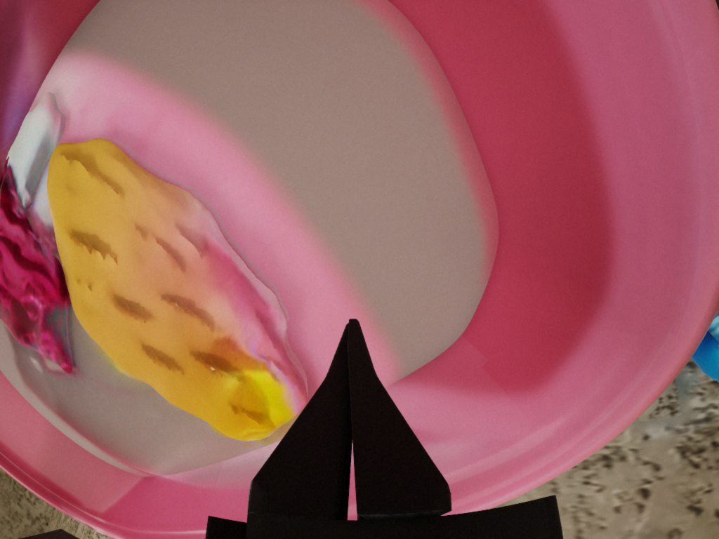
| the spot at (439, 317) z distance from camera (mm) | 226 |
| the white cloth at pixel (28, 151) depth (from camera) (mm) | 144 |
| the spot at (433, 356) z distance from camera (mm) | 244 |
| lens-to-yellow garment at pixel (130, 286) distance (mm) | 190 |
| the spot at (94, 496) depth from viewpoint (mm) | 362 |
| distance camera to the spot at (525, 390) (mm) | 175 |
